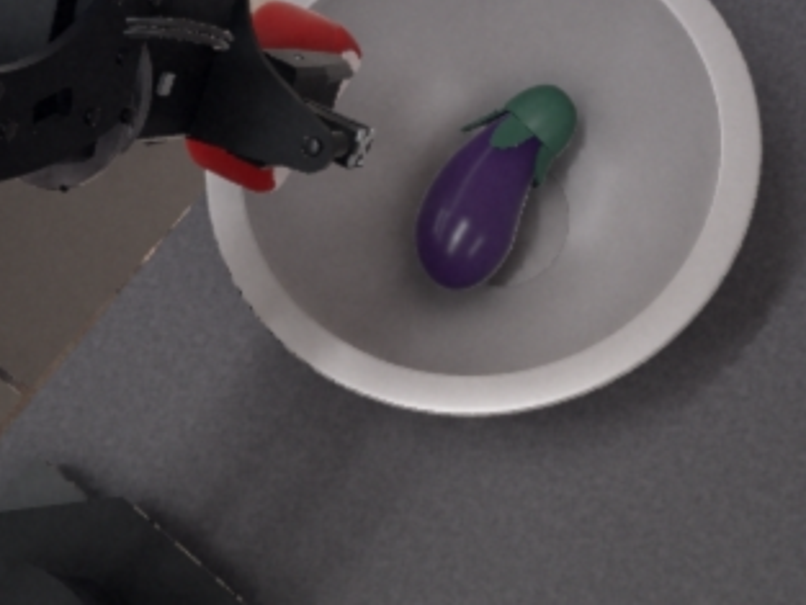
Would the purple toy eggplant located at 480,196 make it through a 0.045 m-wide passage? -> Yes.
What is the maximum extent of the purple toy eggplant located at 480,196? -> About 0.076 m.
